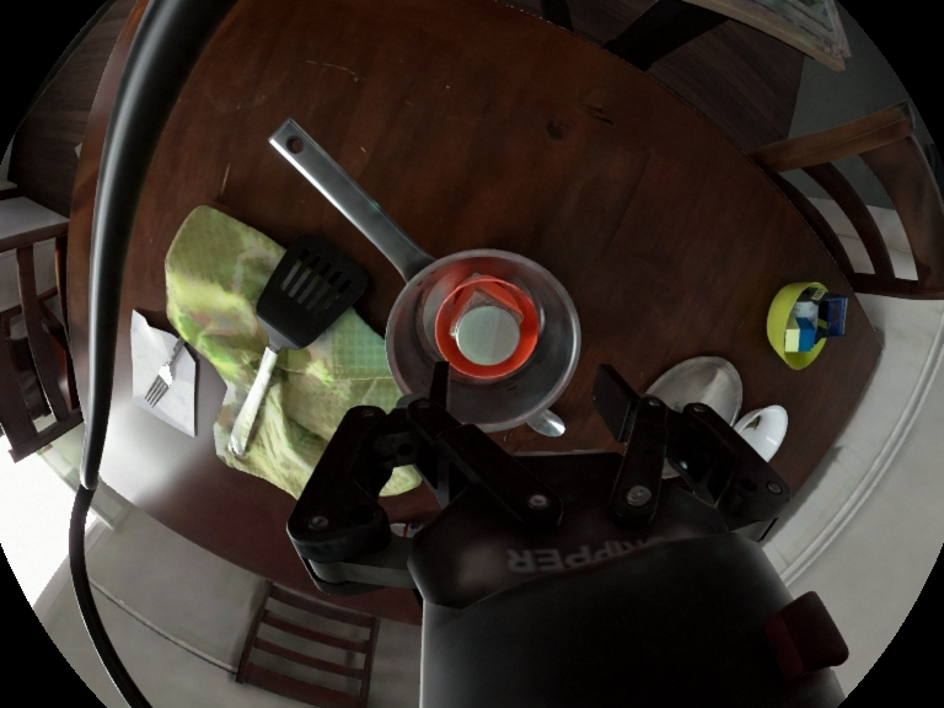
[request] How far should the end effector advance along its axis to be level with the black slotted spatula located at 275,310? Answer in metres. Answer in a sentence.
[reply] The along-axis distance from the fingertips to the black slotted spatula located at 275,310 works out to 0.125 metres.
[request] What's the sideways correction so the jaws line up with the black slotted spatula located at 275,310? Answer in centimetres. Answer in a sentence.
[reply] The TCP must translate sideways to align with the black slotted spatula located at 275,310, by 20.0 centimetres to the left.
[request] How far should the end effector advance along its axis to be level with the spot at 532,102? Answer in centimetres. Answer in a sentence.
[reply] The fingertips would come level with the spot at 532,102 after a forward move of 18.0 centimetres.
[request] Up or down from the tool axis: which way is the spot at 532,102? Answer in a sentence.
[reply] In the end effector's frame, pointing straight at the spot at 532,102 requires the gripper to move up.
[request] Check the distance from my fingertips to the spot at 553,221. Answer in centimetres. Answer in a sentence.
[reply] The separation between the fingertips and the spot at 553,221 measures 19.9 centimetres.
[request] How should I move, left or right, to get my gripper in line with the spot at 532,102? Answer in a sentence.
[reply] In this image, the spot at 532,102 sits on the gripper's right.
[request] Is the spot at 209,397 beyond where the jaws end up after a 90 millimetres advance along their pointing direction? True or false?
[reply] True.
